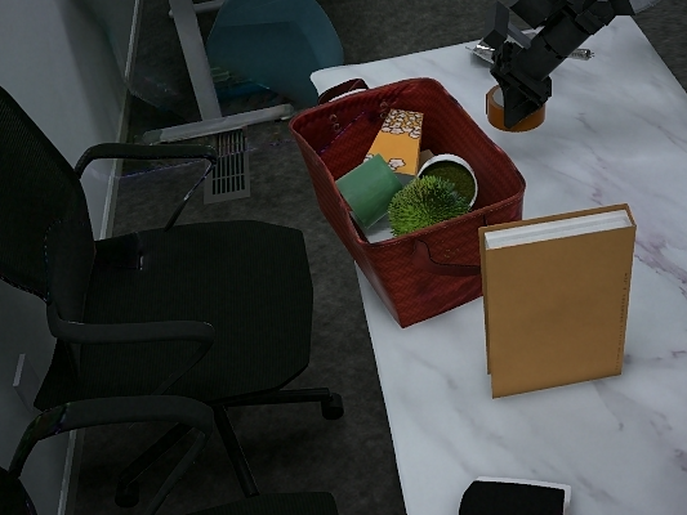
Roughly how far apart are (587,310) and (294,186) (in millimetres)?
1748

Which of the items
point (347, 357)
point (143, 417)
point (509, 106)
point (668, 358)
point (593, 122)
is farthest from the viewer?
point (347, 357)

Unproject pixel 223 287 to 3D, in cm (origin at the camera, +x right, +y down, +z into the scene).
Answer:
(-24.0, 6.1, 183.8)

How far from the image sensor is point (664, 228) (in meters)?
1.381

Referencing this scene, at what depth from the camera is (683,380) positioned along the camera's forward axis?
1.168m

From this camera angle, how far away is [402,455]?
1.142 m

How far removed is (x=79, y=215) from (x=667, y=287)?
1.103 m

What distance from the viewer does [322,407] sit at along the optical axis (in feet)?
6.778

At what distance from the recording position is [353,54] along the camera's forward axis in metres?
3.298

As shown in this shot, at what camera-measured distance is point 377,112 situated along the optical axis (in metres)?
1.508

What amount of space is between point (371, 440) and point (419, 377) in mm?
836

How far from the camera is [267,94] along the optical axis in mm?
3046

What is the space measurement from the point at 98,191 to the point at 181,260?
875 millimetres

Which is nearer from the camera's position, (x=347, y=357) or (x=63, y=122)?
(x=347, y=357)

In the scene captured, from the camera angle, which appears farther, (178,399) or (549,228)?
(178,399)

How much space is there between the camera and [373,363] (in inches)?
86.45

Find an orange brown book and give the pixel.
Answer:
(551, 307)

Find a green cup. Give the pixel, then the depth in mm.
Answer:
(378, 180), 1286 mm

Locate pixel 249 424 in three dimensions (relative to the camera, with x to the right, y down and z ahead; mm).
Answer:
(-217, 385, 2111)
